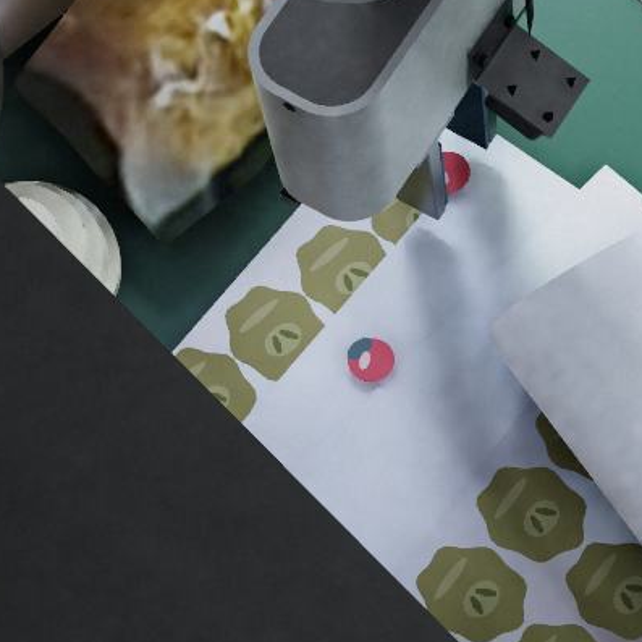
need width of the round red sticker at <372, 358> About 0.02 m across.
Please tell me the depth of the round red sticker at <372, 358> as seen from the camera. That's 1.32 m.
